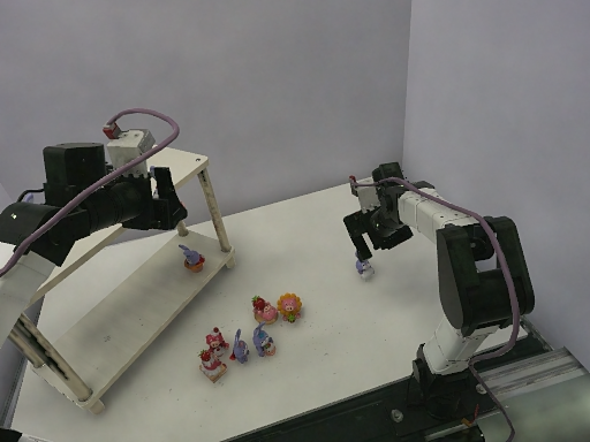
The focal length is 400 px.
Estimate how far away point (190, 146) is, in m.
1.18
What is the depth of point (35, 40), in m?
0.94
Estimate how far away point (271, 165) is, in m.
1.28
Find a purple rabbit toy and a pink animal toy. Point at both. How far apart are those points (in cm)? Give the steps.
Purple rabbit toy: at (242, 345), depth ≈ 87.6 cm
Pink animal toy: at (293, 309), depth ≈ 94.9 cm
Gap in the image plane ≈ 12.7 cm
Depth gap = 94.9 − 87.6 = 7.3 cm
Distance = √(gap in the image plane² + depth gap²) = √(12.7² + 7.3²) = 14.6 cm
